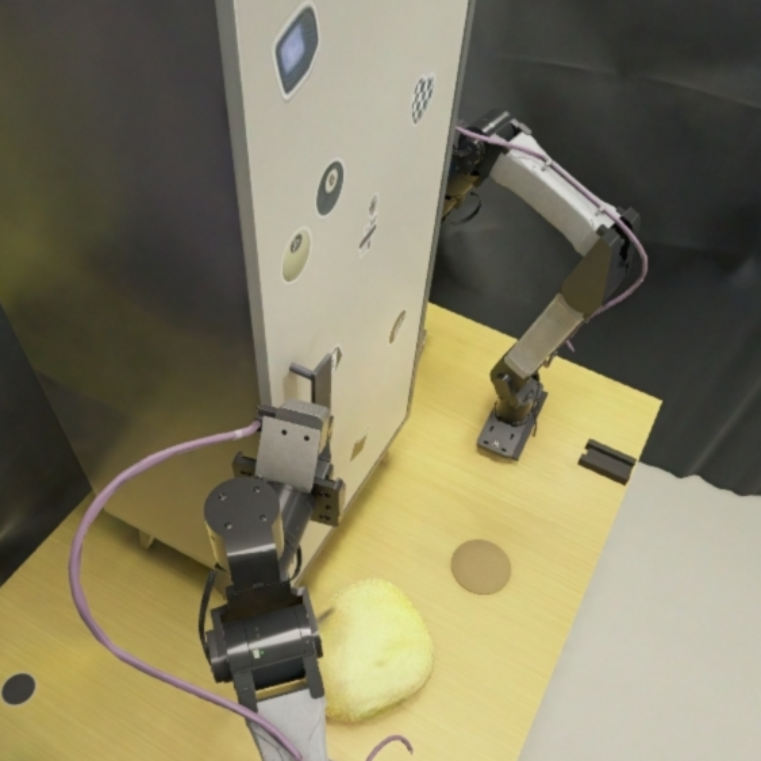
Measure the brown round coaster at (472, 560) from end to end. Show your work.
Physical size ≈ 10.0 cm
Edge pixels: (451, 567), (510, 567)
Size in pixels = 510 - 451 = 59 px
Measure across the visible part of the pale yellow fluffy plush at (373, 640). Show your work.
Physical size ≈ 18.9 cm
Edge pixels: (366, 579), (383, 713)
Size in pixels = √((383 - 366)² + (713 - 579)²) = 135 px
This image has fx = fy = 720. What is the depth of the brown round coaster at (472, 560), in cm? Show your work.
Depth = focal length × physical size / size in pixels = 720 × 10.0 / 59 = 122.0 cm
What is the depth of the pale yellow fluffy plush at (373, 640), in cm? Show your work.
Depth = focal length × physical size / size in pixels = 720 × 18.9 / 135 = 100.8 cm
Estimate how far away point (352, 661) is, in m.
0.980
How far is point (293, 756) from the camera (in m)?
0.531
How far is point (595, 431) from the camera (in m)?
1.385
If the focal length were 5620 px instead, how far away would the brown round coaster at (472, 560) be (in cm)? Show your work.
Depth = focal length × physical size / size in pixels = 5620 × 10.0 / 59 = 952.5 cm
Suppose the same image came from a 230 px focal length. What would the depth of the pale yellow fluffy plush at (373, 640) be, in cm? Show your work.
Depth = focal length × physical size / size in pixels = 230 × 18.9 / 135 = 32.2 cm
